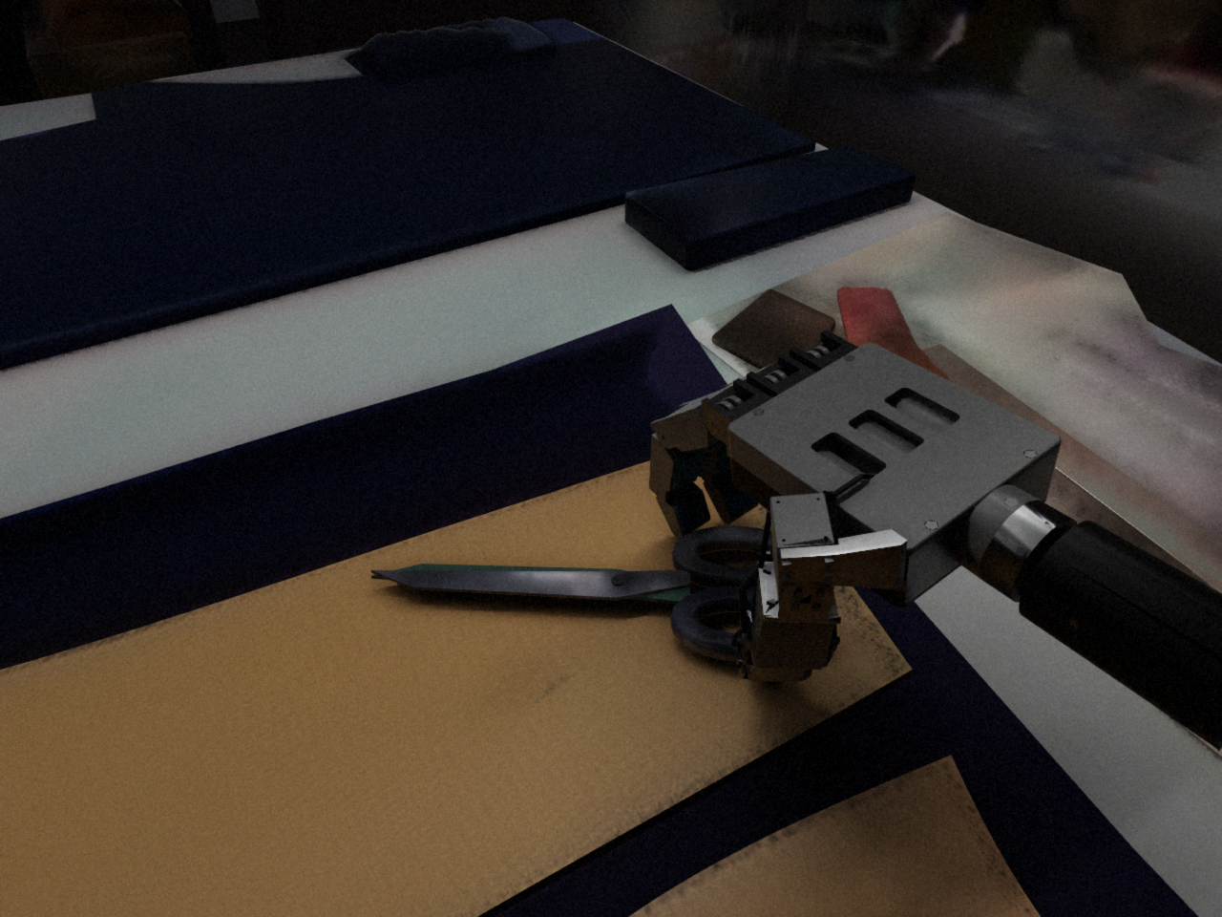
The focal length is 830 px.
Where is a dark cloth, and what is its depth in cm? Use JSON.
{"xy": [397, 46], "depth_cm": 134.9}
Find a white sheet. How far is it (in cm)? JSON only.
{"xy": [263, 73], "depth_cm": 132.7}
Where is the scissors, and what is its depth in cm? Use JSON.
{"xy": [686, 627], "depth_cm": 48.2}
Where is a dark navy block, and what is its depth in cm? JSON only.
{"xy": [674, 212], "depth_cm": 88.3}
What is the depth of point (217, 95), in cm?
125.1
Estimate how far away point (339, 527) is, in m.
0.577
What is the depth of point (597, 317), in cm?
79.0
